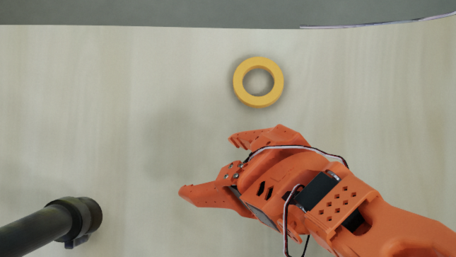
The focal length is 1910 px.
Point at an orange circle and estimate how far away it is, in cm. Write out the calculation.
Location: (237, 85)
Opposite edges: (258, 56), (258, 108)
Size in the image = 108 - 56 = 52 px
Real size ≈ 4.3 cm
Distance = focal length × real size / size in the image = 1910 × 4.3 / 52 = 157.9 cm
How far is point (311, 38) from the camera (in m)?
1.61
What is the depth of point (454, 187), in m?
1.57
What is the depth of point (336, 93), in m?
1.59
